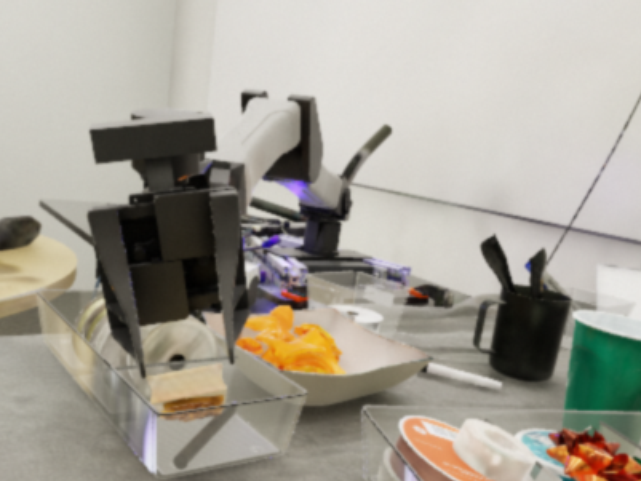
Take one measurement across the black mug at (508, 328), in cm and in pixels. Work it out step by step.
Actual span ≈ 10.1 cm
Edge pixels: (476, 320), (561, 341)
Span in the image = sqrt((561 - 476)^2 + (341 - 320)^2) = 88 px
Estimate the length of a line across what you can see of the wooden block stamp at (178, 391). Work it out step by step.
Actual span ≈ 4.8 cm
Edge pixels: (151, 396), (224, 383)
Span in the image = sqrt((224 - 151)^2 + (396 - 383)^2) = 74 px
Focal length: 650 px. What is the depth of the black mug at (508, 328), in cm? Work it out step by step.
Depth = focal length * actual span / span in the image = 650 * 10.1 / 88 = 74.6 cm
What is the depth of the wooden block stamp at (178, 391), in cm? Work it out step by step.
Depth = focal length * actual span / span in the image = 650 * 4.8 / 74 = 42.2 cm
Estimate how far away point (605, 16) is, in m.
1.452
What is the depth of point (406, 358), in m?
0.670
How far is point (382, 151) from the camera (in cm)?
209.5
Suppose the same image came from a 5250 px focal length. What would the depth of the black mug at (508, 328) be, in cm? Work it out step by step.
Depth = focal length * actual span / span in the image = 5250 * 10.1 / 88 = 602.6 cm
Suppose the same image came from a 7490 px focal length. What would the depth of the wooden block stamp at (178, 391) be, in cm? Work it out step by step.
Depth = focal length * actual span / span in the image = 7490 * 4.8 / 74 = 485.8 cm
